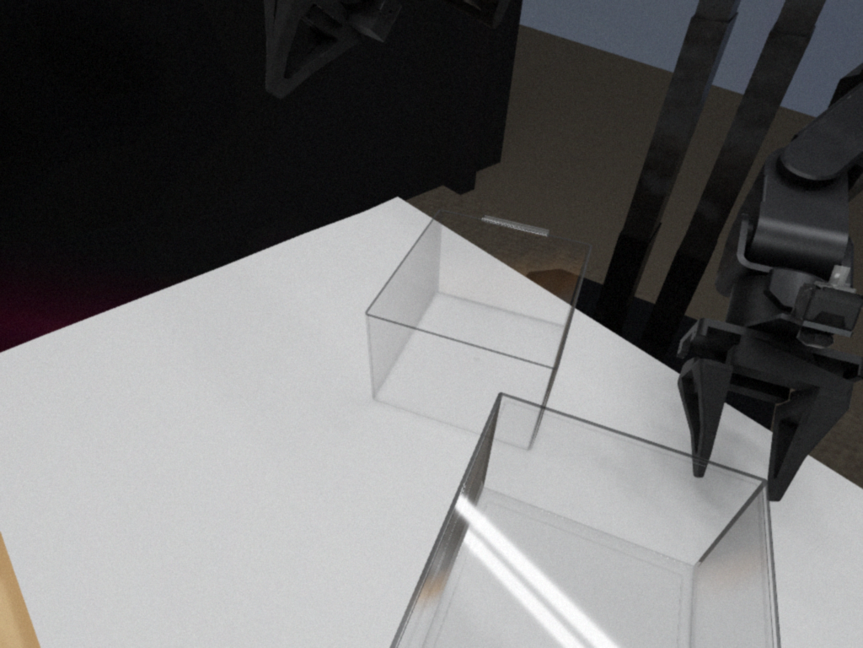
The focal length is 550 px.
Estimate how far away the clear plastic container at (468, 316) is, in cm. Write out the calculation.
Real size: about 19.4 cm
Endpoints: (439, 421), (496, 217)
Size in the image = sqrt((496 - 439)^2 + (421 - 217)^2) = 212 px
Distance from the camera = focal length * real size / size in the image = 550 * 19.4 / 212 = 50.3 cm
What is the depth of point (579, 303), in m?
1.342
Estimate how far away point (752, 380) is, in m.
0.406
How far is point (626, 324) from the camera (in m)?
1.292
